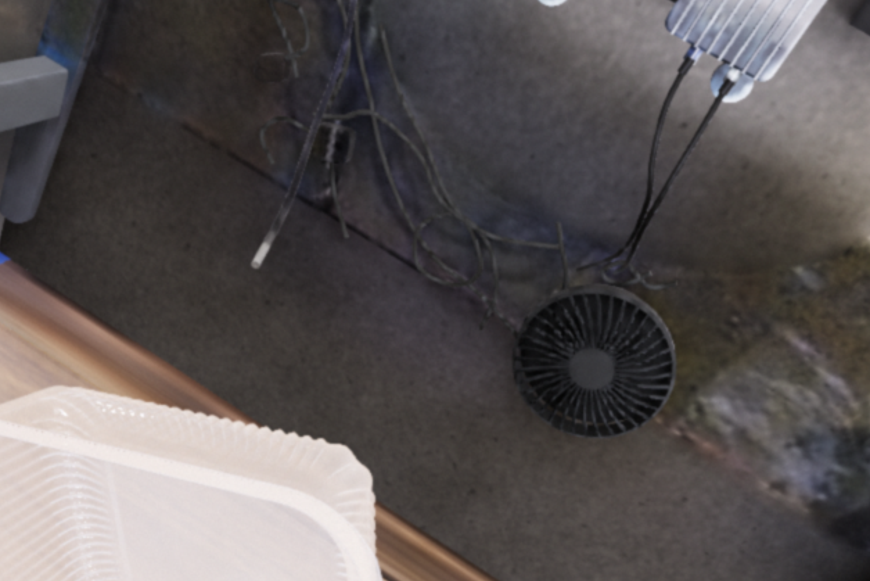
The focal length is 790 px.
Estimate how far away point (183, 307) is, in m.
1.327
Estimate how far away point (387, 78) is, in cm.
105.1
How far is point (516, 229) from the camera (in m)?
1.073
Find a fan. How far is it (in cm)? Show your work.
Pixel: (617, 350)
Edges: (512, 361), (675, 361)
Apparent size = 675 − 512 = 163 px
Physical size ≈ 20.7 cm
Depth = focal length × physical size / apparent size = 790 × 20.7 / 163 = 100.3 cm
